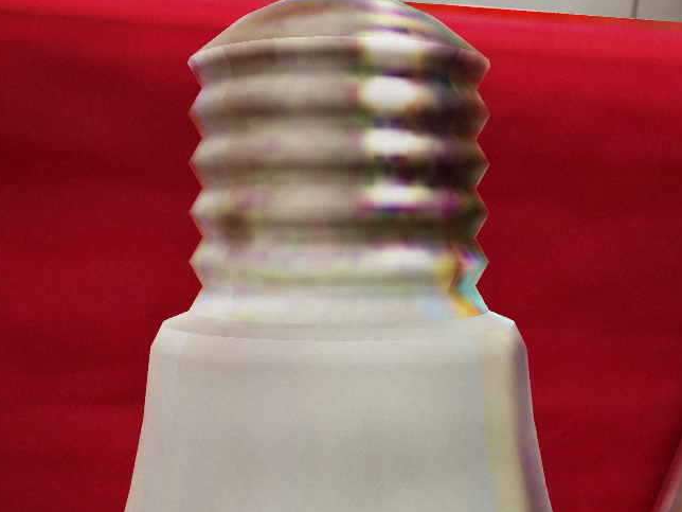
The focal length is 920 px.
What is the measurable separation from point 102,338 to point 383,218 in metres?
0.128

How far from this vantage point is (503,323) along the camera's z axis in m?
0.077

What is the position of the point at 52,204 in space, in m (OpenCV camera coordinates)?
(-0.055, -0.010, 0.178)

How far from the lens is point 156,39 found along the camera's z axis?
0.548 ft

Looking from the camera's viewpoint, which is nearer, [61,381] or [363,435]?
[363,435]

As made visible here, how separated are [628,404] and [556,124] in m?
0.061

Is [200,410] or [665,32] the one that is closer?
[200,410]

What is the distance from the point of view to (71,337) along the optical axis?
0.186 m

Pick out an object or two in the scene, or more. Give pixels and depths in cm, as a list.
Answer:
- white light bulb (280,378): 6.6 cm

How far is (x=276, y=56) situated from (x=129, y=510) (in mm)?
38

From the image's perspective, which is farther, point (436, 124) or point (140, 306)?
point (140, 306)

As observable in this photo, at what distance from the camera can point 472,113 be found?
0.075 meters

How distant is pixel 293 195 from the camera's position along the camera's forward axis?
0.230 ft

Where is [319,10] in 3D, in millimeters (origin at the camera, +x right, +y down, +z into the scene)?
(-2, -19, 72)

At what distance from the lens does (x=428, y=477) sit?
0.218 feet

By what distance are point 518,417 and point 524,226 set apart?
10.8cm

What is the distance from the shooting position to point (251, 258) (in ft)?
0.234

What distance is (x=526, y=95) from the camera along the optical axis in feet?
0.554
